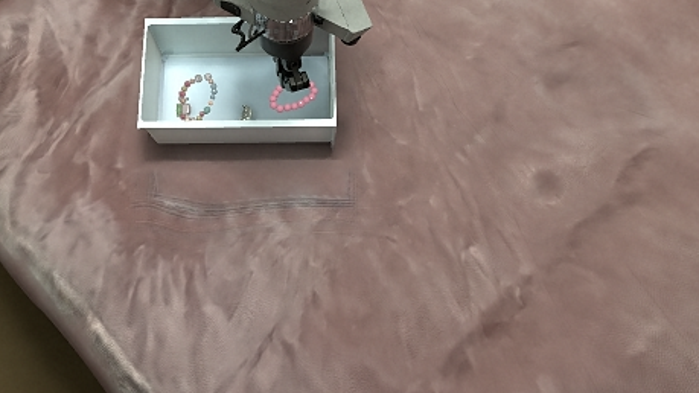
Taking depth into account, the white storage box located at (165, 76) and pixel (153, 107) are 8 cm apart.
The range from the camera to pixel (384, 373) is 94 cm.
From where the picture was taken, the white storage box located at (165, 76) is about 106 cm away.
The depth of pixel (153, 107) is 101 cm.
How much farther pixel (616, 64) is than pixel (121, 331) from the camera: 17 cm.
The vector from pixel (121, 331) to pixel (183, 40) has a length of 46 cm.
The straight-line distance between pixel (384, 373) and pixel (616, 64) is 62 cm.
